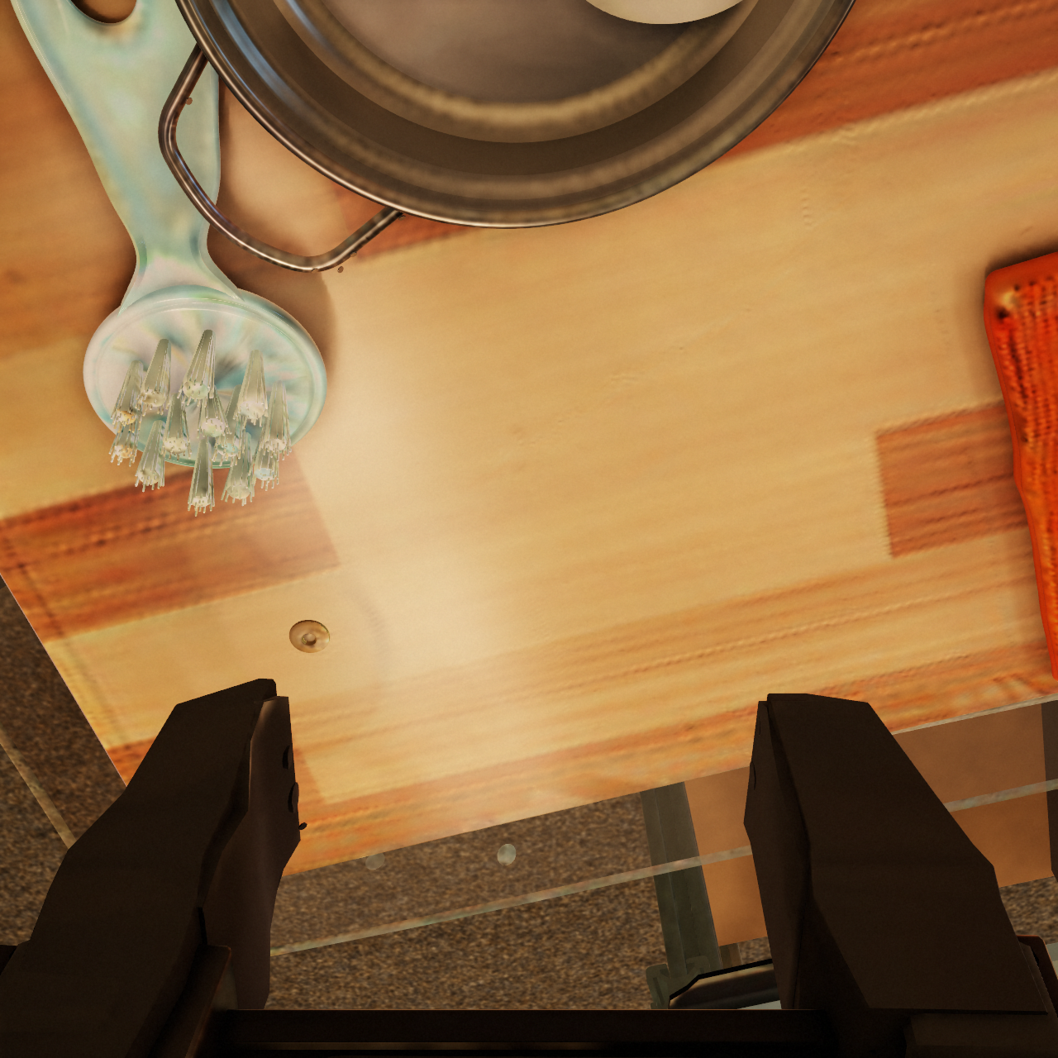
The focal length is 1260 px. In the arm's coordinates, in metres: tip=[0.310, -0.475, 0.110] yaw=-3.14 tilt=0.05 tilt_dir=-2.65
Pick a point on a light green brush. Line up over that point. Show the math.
Light green brush: at (256, 398)
Where the gripper would land: (506, 394)
Offset right in the picture ≈ -0.041 m
Offset up in the picture ≈ 0.013 m
Picture right, in the arm's axes = (cos(yaw), sin(yaw)) = (cos(-3.14), sin(-3.14)) = (-1.000, -0.002)
Picture up, in the arm's axes = (-sin(yaw), cos(yaw)) = (0.002, -1.000)
Move = offset right × picture right + offset up × picture up = -0.041 × (-1.000, -0.002) + 0.013 × (0.002, -1.000) = (0.041, -0.013) m
Target = tip + move = (0.310, -0.475) + (0.041, -0.013) = (0.351, -0.488) m
Distance to move = √(0.041² + (-0.013)²) = 0.043 m
Lined up to begin with (within 0.02 m)? 0.043 ≥ 0.02, so no
